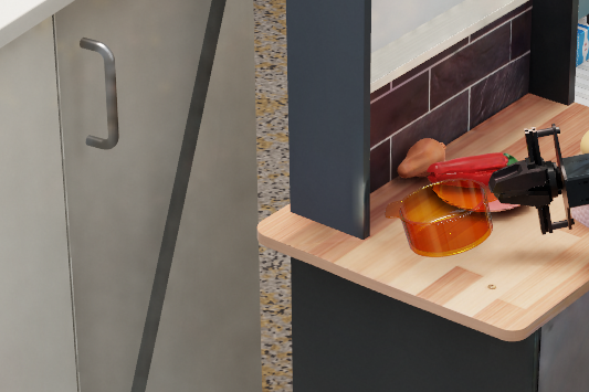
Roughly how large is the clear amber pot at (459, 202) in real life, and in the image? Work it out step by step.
True size ≈ 8.7 cm
Edges: (406, 237), (496, 193)
Size in pixels = sqrt((496 - 406)^2 + (237 - 193)^2) = 100 px
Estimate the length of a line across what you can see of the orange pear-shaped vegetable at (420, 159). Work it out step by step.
True size ≈ 5.0 cm
Edges: (401, 177), (440, 142)
Size in pixels = sqrt((440 - 401)^2 + (177 - 142)^2) = 52 px
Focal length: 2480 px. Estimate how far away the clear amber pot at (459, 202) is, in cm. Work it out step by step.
Depth = focal length * true size / size in pixels = 2480 * 8.7 / 100 = 215.8 cm
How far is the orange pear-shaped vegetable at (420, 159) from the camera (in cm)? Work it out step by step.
Depth = focal length * true size / size in pixels = 2480 * 5.0 / 52 = 238.5 cm
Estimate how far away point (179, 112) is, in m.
2.471
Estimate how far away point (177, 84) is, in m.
2.453
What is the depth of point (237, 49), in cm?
251.3
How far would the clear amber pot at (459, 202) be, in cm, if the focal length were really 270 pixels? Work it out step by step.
Depth = focal length * true size / size in pixels = 270 * 8.7 / 100 = 23.5 cm
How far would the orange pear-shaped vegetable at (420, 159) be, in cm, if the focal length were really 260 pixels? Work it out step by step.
Depth = focal length * true size / size in pixels = 260 * 5.0 / 52 = 25.0 cm
